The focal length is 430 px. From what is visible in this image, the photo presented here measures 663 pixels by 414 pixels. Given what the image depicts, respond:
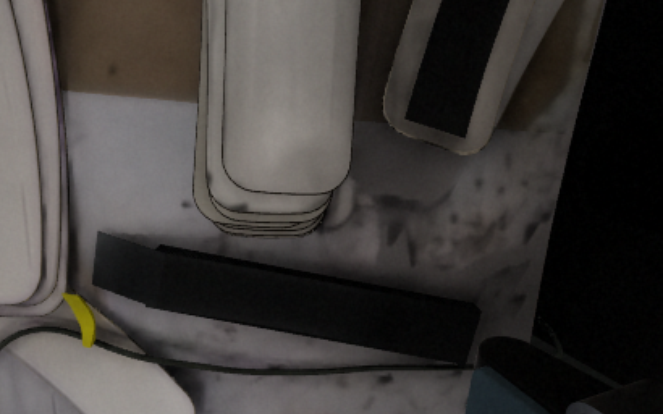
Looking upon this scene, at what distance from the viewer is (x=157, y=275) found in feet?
0.893

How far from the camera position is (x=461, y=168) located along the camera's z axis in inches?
11.92

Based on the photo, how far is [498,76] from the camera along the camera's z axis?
281mm

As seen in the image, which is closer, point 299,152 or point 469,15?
point 299,152

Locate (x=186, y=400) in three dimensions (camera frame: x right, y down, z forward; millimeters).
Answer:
(-104, 137, 288)

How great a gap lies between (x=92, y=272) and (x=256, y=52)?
0.640 feet

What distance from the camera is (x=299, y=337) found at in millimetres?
314

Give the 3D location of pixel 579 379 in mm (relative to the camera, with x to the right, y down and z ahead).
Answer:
(50, 36, 93)

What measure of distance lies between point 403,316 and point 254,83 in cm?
18.2

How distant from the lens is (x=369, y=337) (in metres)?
0.297

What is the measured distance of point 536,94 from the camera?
0.298 m

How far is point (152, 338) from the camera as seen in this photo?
302 millimetres

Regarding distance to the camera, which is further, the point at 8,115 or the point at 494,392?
the point at 8,115

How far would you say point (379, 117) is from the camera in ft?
0.951

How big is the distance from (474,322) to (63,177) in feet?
0.979

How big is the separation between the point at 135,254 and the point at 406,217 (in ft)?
0.620

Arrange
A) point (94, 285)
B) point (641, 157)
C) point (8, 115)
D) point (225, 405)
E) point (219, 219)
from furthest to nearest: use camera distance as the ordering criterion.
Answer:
point (641, 157) > point (225, 405) > point (94, 285) > point (8, 115) > point (219, 219)

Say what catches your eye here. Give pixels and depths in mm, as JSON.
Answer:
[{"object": "elongated rounded strip", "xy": [492, 7], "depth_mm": 278}, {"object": "long black rectangular bar", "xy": [201, 288], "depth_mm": 277}]
